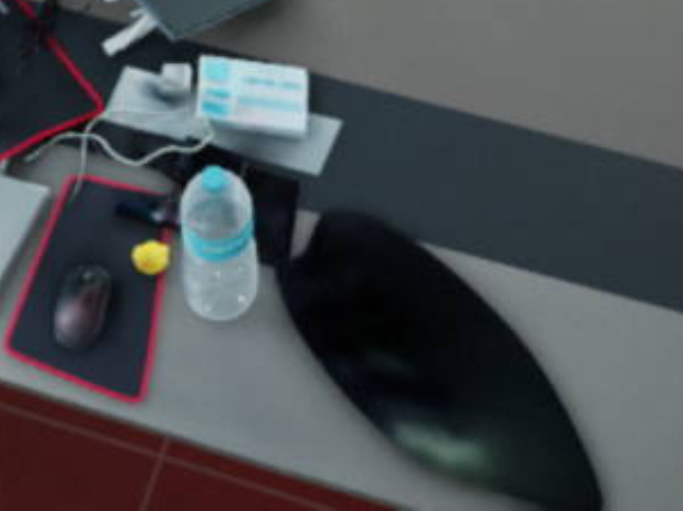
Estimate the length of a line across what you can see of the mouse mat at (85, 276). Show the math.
Real size ~ 17.9 cm
Opposite edges: (35, 258), (160, 305)
Size in pixels = sqrt((160 - 35)**2 + (305 - 258)**2) = 134 px
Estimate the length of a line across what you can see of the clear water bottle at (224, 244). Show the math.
Real size ~ 9.5 cm
Opposite edges: (181, 246), (255, 244)
Size in pixels = sqrt((255 - 181)**2 + (246 - 244)**2) = 74 px
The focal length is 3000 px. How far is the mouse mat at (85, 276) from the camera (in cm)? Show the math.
Depth = focal length * real size / size in pixels = 3000 * 17.9 / 134 = 400.7 cm
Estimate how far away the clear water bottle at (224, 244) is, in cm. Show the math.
Depth = focal length * real size / size in pixels = 3000 * 9.5 / 74 = 385.1 cm
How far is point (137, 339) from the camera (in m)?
3.894
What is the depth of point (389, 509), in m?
4.527
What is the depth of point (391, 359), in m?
3.802
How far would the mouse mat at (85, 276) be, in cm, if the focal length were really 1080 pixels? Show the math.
Depth = focal length * real size / size in pixels = 1080 * 17.9 / 134 = 144.3 cm
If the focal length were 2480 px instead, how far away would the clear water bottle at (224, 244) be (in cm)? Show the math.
Depth = focal length * real size / size in pixels = 2480 * 9.5 / 74 = 318.4 cm
